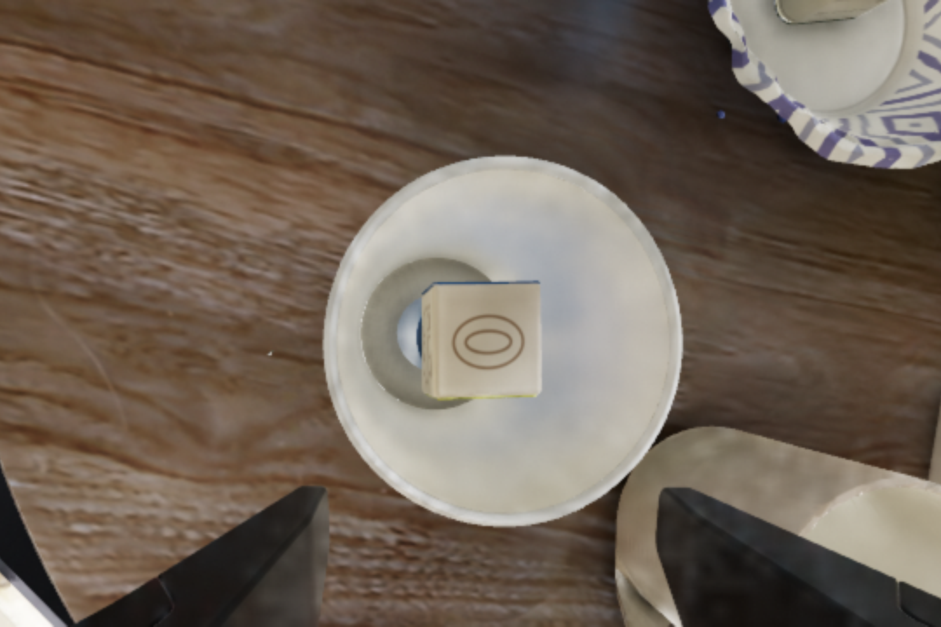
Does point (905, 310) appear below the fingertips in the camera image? no
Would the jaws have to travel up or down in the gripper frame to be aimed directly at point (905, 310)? down
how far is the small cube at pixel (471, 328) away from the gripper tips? 80 millimetres
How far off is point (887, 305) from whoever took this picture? 304 millimetres
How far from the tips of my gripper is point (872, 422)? 274 millimetres
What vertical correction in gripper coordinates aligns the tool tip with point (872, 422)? down by 60 millimetres
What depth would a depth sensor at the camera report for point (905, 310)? 305 millimetres
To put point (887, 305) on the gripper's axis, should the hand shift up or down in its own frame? down
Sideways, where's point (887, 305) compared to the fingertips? right by 194 millimetres
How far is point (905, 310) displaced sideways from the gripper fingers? right by 202 millimetres
